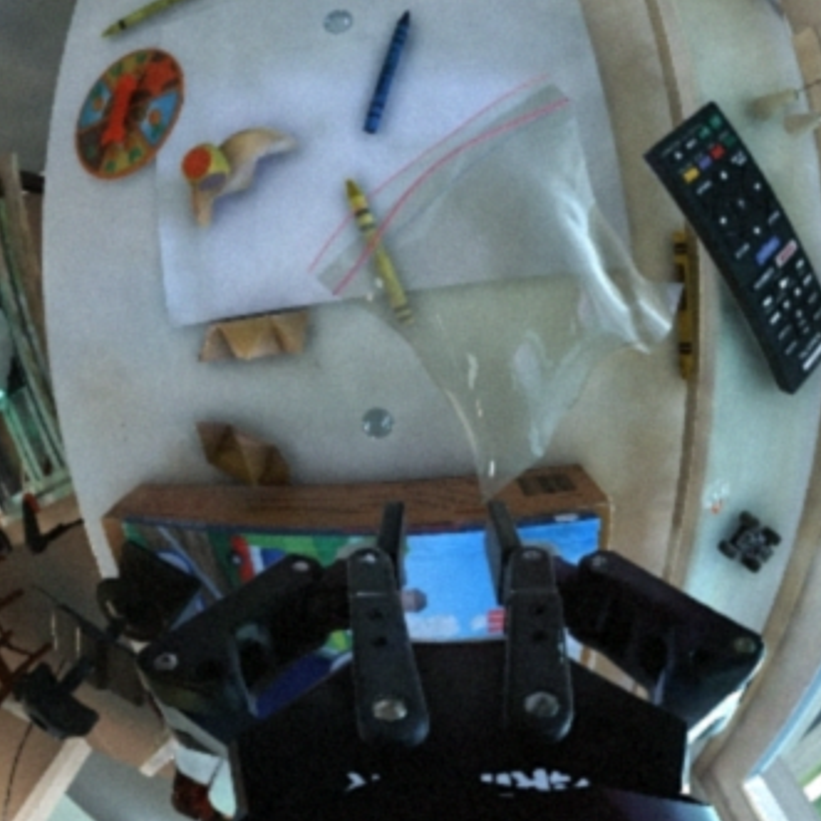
- What do the fingertips have to move, sideways, up/down and forward/back, to reach the round spinner?
- Left by 19.0 centimeters / up by 22.6 centimeters / forward by 9.0 centimeters.
- What do the fingertips have to move, sideways, up/down and forward/back, to reach the point at (x=102, y=63)?
- Left by 24.5 centimeters / up by 26.8 centimeters / forward by 9.3 centimeters.
- What do the fingertips have to move, sideways, up/down and forward/back, to reach the clear plastic bag at (x=442, y=251)?
- Left by 0.0 centimeters / up by 10.3 centimeters / forward by 4.2 centimeters.
